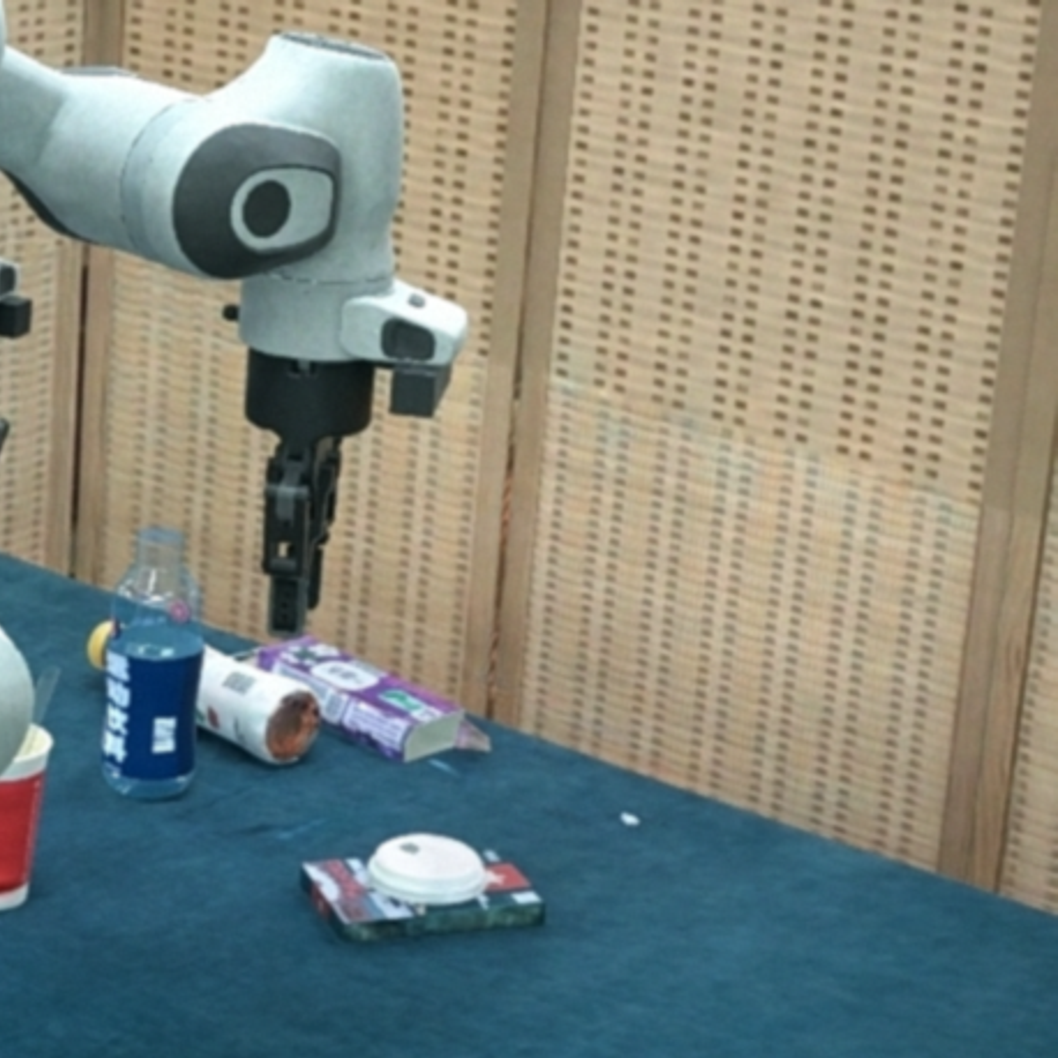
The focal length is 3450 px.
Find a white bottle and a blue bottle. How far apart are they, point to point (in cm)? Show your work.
White bottle: pixel (252, 698), depth: about 259.6 cm
Blue bottle: pixel (142, 747), depth: about 251.3 cm
Offset in the image plane: about 8.5 cm
Depth offset = 259.6 - 251.3 = 8.3 cm
Distance = sqrt(offset in the image plane^2 + depth offset^2) = sqrt(8.5^2 + 8.3^2) = 11.9 cm
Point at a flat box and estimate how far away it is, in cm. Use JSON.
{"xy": [370, 911], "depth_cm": 233.2}
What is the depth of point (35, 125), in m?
1.917
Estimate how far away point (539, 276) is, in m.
3.027
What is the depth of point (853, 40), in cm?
277.7
